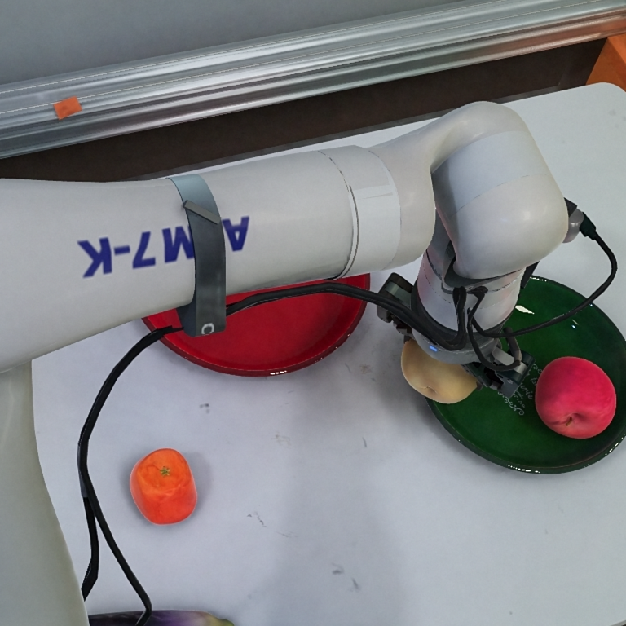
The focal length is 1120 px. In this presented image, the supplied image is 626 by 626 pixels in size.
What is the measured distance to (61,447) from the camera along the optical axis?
3.437 ft

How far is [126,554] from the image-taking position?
1002 millimetres

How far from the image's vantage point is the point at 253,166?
1.884 feet

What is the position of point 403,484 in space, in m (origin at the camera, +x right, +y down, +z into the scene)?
(0.086, 0.163, 1.070)

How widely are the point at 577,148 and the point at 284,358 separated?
460 millimetres

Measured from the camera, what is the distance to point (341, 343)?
3.615 ft

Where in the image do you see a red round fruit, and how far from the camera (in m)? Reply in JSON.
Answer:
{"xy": [583, 406], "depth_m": 1.051}

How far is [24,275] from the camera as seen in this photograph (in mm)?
486

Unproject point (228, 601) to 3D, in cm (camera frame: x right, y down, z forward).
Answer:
(-7.4, 25.4, 99.1)

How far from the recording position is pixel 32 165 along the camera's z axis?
1425mm

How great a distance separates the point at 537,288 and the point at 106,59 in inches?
22.58

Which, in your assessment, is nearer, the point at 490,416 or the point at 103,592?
the point at 103,592

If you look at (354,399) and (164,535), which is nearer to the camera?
(164,535)

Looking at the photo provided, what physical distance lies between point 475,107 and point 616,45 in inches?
39.09

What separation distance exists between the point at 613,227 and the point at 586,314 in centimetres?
14.7

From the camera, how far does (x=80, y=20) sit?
1.26 meters

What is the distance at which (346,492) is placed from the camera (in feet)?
3.47

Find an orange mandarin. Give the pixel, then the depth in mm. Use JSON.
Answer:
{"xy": [156, 491], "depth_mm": 982}

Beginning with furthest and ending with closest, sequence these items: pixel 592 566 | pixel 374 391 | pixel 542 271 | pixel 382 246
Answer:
pixel 542 271
pixel 374 391
pixel 592 566
pixel 382 246
